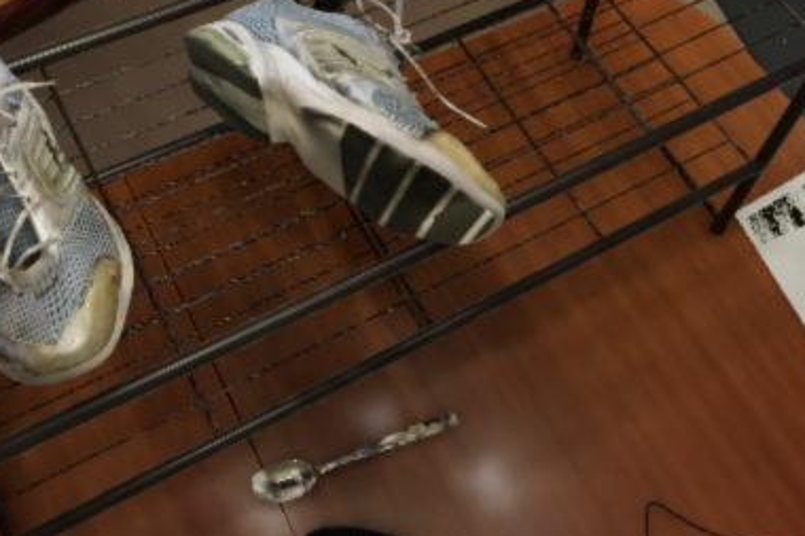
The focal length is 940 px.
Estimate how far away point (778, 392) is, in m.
0.984
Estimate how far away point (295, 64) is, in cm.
64.9
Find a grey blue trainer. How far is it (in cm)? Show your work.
Pixel: (342, 60)
Edge pixels: (218, 21), (505, 209)
Apparent size = √((505 - 218)² + (209 - 21)²) = 343 px
Real size ≈ 24.8 cm
Distance = focal length × real size / apparent size = 940 × 24.8 / 343 = 68.0 cm
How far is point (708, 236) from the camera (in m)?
1.069
